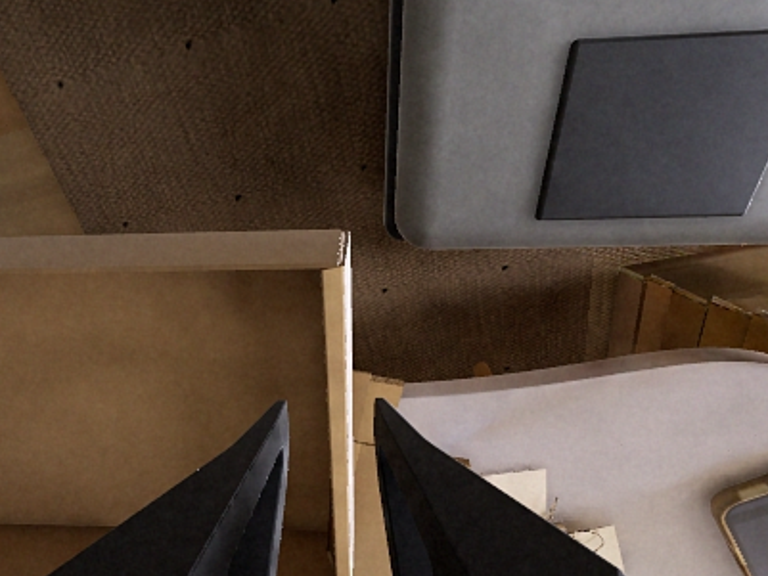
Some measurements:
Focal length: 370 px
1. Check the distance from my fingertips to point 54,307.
That's about 15.3 cm.
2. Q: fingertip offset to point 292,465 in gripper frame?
Roughly 2.3 cm to the left, 9.7 cm down and 6.5 cm forward.
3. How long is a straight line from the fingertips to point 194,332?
About 9.7 cm.
